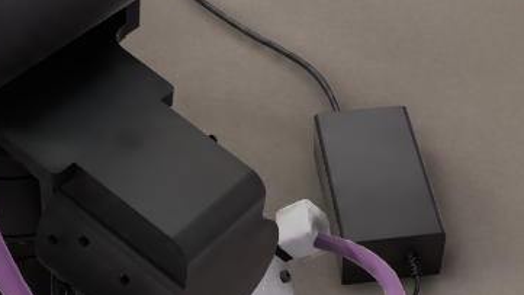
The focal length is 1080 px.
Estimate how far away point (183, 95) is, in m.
0.730
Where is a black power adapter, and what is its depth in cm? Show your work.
Position in the image: (399, 192)
Endpoints: (323, 205), (429, 182)
Apparent size = sqrt((429 - 323)^2 + (205 - 182)^2) = 108 px
True size: about 6.6 cm
Depth = focal length * true size / apparent size = 1080 * 6.6 / 108 = 66.0 cm
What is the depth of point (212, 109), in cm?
72.1
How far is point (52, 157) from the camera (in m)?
0.316
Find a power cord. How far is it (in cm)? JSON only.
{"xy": [280, 48], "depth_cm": 74.2}
